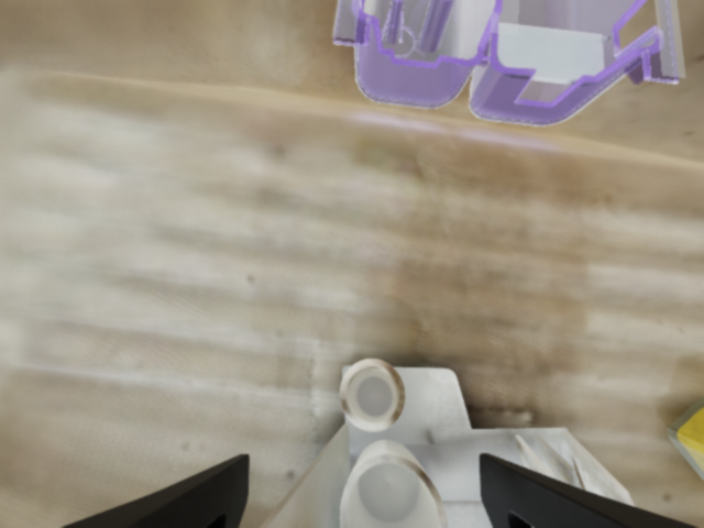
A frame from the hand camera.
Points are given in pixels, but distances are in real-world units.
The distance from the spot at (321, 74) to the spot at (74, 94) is two hundred twenty-two millimetres.
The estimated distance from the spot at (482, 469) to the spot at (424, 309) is fifty-seven millimetres.
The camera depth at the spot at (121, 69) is one hundred sixty-six millimetres.
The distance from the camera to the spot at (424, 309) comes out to one hundred fifteen millimetres.
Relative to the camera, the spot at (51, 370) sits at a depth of one hundred nine millimetres.
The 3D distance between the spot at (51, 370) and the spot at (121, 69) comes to one hundred eighty-five millimetres.
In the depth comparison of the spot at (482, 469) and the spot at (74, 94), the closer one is the spot at (482, 469).
